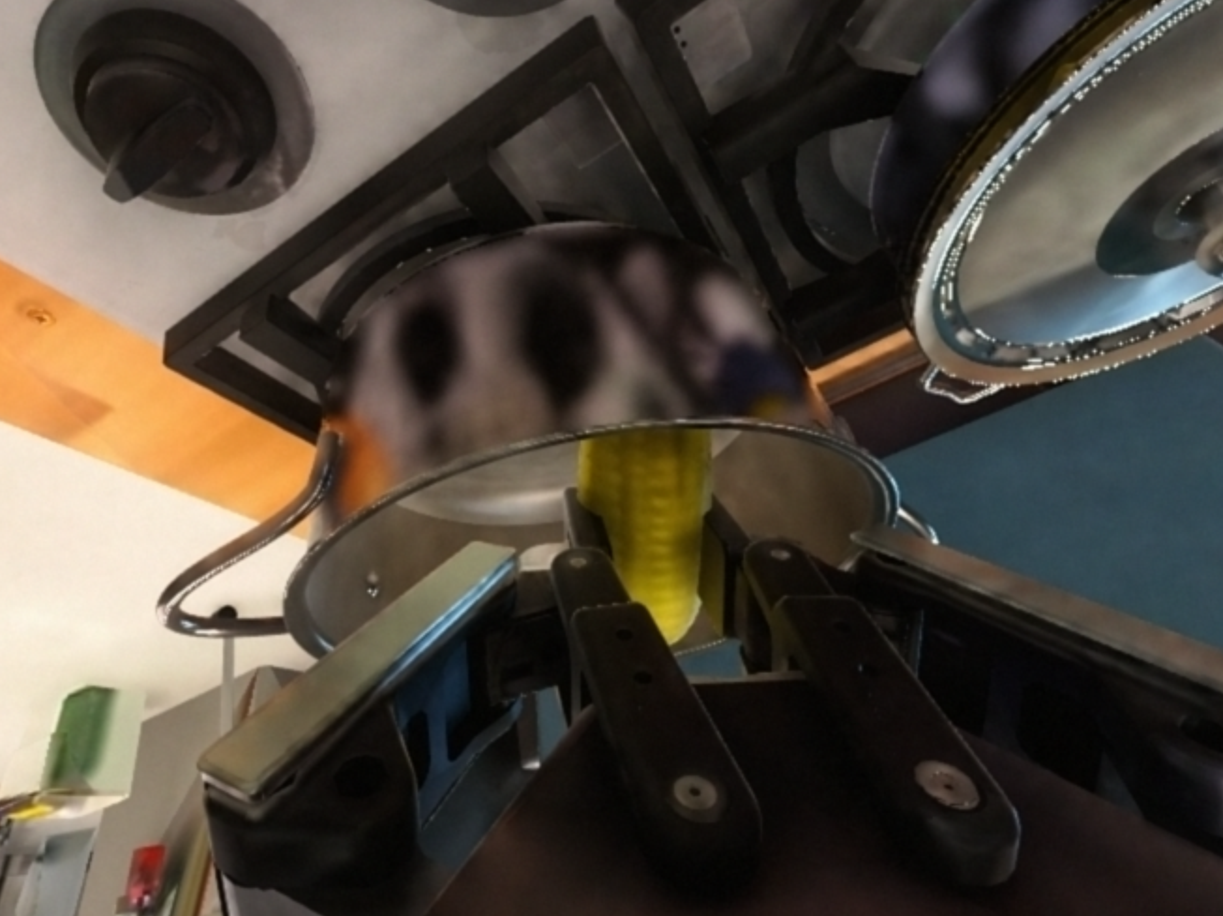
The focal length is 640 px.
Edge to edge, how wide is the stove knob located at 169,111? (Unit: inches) 1.3 inches.
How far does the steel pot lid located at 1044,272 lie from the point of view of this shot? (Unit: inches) 4.8 inches.
